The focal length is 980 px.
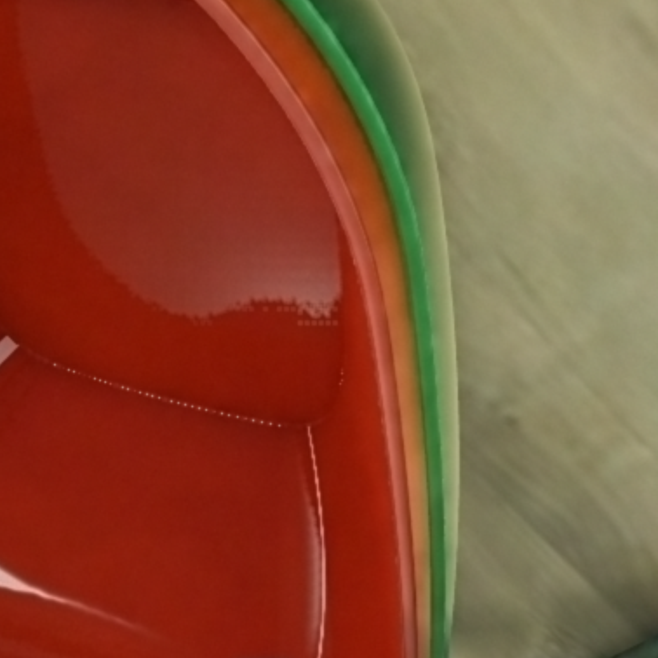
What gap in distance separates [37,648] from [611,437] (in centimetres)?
14.1

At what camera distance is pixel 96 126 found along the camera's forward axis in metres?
0.20

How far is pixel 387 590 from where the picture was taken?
0.650 ft

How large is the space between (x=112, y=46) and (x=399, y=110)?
0.359 feet

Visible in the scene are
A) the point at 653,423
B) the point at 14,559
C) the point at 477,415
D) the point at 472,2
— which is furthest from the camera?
the point at 14,559

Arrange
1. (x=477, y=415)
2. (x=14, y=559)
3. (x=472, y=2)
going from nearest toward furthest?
(x=472, y=2) → (x=477, y=415) → (x=14, y=559)

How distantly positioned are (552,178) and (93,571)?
0.472 ft

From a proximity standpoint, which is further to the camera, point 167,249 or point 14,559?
point 14,559

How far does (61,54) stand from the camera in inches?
7.78

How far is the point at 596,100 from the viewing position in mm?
169

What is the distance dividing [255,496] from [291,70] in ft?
0.53

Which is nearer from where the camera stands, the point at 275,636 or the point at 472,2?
the point at 472,2

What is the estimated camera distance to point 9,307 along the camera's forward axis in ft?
0.83

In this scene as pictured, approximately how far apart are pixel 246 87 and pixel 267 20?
10.0 cm

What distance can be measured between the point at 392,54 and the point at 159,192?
112 millimetres

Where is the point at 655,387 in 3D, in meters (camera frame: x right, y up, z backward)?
(0.068, -0.012, -0.199)

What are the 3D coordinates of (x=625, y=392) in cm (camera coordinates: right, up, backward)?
(6.3, -1.3, -20.3)

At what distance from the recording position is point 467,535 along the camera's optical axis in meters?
0.25

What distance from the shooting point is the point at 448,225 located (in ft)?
0.65

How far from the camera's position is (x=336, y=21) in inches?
3.59

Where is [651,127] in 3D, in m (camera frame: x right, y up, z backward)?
(0.057, 0.035, -0.167)

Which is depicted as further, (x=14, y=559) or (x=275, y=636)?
(x=14, y=559)

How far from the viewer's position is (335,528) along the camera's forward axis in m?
0.22
